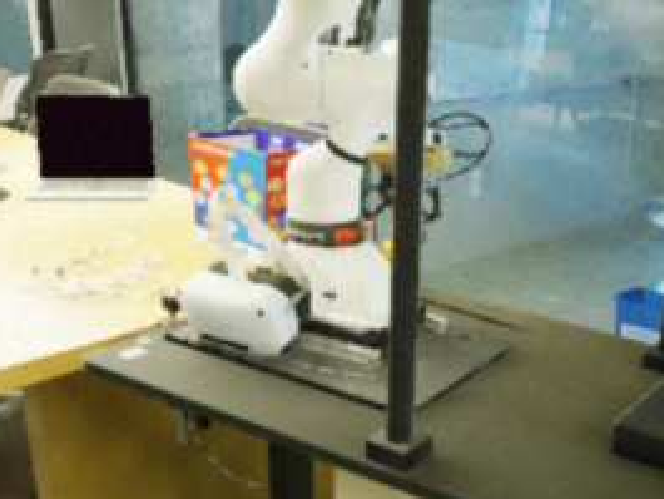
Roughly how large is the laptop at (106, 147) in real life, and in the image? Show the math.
Actual size: about 29.9 cm
Opposite edges: (37, 147), (155, 147)
Apparent size = 155 - 37 = 118 px
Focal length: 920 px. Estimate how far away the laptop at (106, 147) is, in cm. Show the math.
Distance = focal length * actual size / apparent size = 920 * 29.9 / 118 = 233.1 cm
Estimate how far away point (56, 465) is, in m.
1.57
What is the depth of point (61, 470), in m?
1.58
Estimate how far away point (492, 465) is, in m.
1.11
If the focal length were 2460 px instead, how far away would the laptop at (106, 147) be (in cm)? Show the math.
Distance = focal length * actual size / apparent size = 2460 * 29.9 / 118 = 623.3 cm
